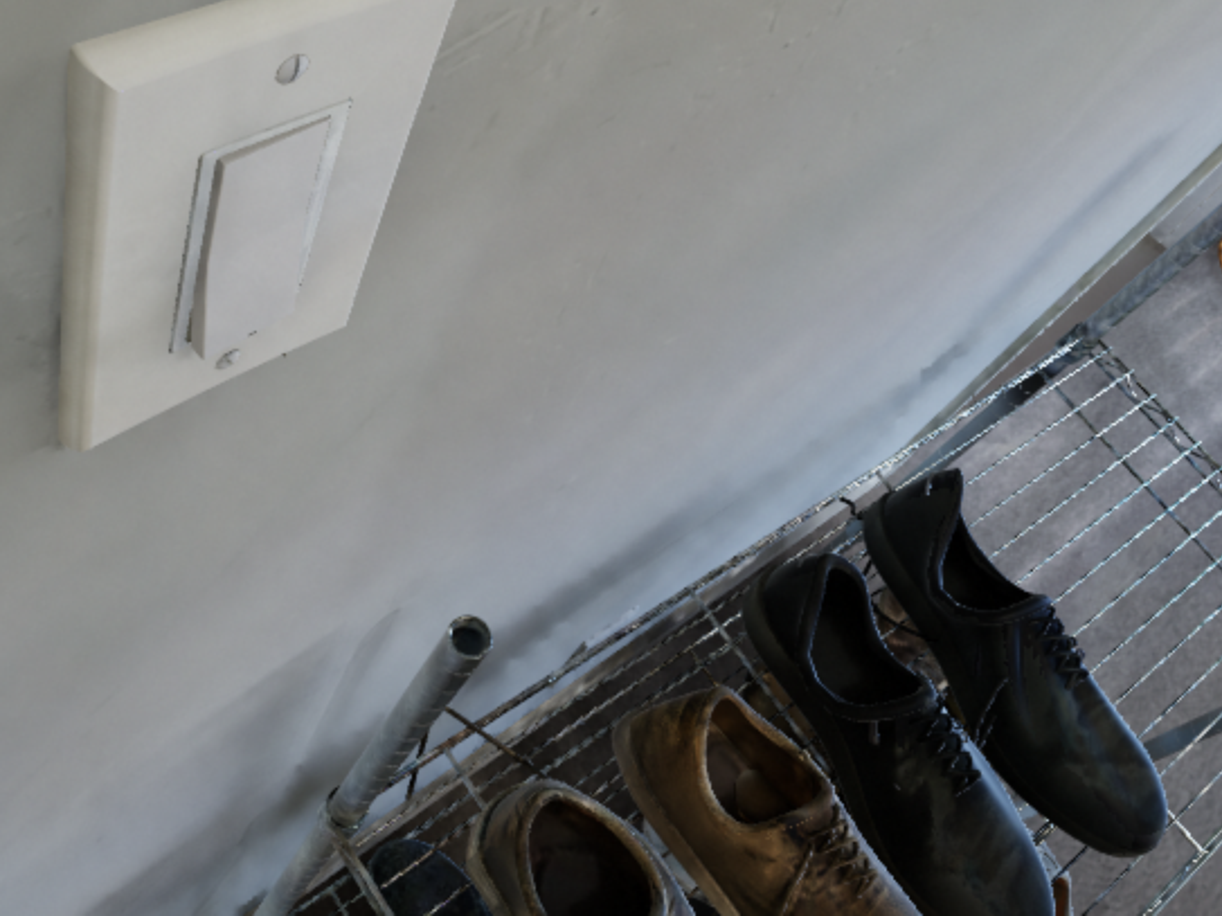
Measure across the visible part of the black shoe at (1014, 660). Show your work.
Physical size ≈ 10.5 cm
Endpoints: (956, 701), (1064, 627)
Size in the image = √((1064 - 956)² + (701 - 627)²) = 131 px
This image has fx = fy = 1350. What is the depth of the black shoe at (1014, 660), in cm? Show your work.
Depth = focal length × physical size / size in the image = 1350 × 10.5 / 131 = 108.2 cm
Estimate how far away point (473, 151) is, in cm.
33.0
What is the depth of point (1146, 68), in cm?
80.7
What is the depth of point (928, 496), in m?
1.053
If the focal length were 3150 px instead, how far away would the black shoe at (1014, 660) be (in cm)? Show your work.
Depth = focal length × physical size / size in the image = 3150 × 10.5 / 131 = 252.5 cm
